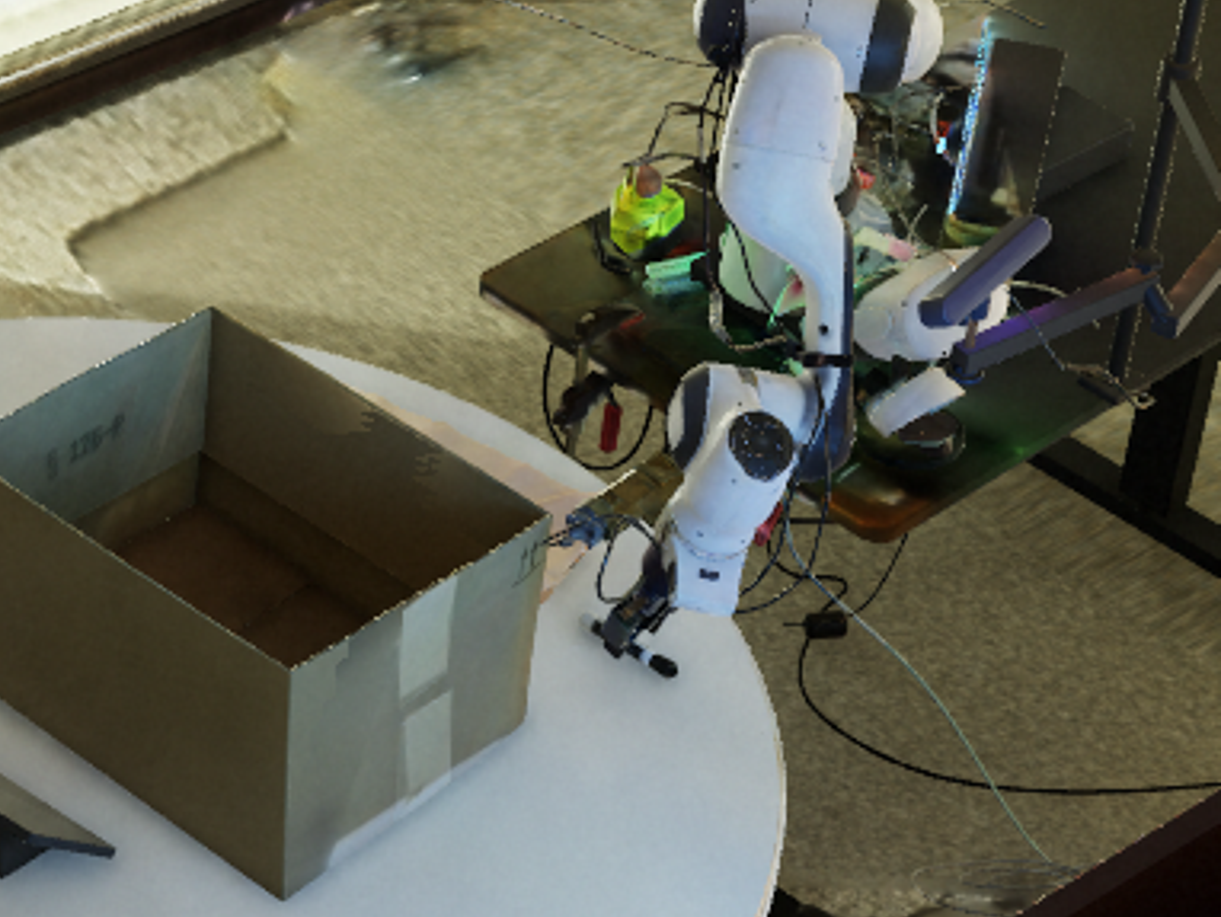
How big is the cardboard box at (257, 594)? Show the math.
True span: about 57.0 cm
Edge pixels: (9, 415), (483, 756)
Apparent span = sqrt((483 - 9)^2 + (756 - 415)^2) = 584 px
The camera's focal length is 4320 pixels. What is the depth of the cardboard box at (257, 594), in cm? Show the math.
Depth = focal length * true span / apparent span = 4320 * 57.0 / 584 = 421.6 cm
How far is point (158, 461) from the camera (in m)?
4.41
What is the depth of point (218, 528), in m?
4.49
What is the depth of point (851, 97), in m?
5.14
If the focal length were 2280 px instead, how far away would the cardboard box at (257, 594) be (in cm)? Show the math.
Depth = focal length * true span / apparent span = 2280 * 57.0 / 584 = 222.5 cm
